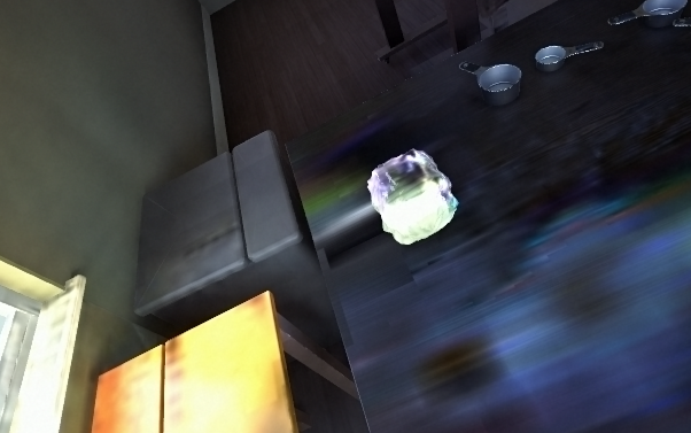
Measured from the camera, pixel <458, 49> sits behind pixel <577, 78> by 58 cm.
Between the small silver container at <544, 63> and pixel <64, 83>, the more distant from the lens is pixel <64, 83>.
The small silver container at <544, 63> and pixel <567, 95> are 9 cm apart.
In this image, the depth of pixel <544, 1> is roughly 224 cm.
